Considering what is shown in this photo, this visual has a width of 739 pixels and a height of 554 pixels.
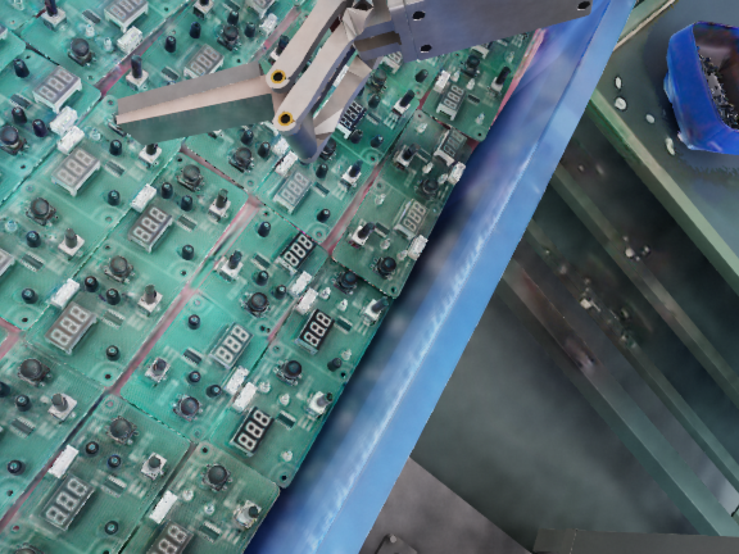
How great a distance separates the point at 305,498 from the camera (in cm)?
35.0

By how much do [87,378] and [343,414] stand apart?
0.447 ft

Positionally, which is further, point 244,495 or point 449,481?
point 449,481

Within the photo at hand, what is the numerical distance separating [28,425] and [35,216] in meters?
0.109

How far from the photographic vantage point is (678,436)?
1351 millimetres

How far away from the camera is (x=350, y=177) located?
0.447 m

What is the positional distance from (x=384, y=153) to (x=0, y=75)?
9.17 inches

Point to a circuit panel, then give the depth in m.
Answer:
(190, 373), 0.377 m

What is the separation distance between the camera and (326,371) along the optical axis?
0.416m

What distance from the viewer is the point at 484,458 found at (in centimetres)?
119.0

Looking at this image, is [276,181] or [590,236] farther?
[590,236]

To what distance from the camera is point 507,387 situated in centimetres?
124.7

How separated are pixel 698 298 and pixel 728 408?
0.232 meters

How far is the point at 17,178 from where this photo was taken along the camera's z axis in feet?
1.263

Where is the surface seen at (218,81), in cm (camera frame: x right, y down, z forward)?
(-6.0, -7.8, 28.0)

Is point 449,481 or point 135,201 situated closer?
point 135,201

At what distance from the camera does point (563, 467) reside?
1239 millimetres

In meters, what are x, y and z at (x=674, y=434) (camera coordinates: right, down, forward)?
(0.605, 0.312, 1.349)

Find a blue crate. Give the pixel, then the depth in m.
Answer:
(702, 123), 0.771 m
